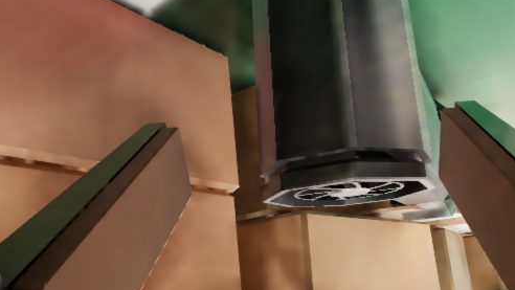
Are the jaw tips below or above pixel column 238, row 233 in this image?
Above.
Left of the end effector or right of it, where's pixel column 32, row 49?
left
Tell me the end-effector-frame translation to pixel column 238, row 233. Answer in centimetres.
left: 3.2, then down: 7.2, then forward: 7.9
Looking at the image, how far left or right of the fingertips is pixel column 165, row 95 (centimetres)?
left: 4.7
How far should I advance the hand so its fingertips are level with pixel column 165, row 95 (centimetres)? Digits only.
5.5
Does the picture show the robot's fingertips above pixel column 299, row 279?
Yes.
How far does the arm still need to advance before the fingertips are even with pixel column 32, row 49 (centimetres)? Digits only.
3.0
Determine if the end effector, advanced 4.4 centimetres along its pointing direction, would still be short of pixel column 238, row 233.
Yes.
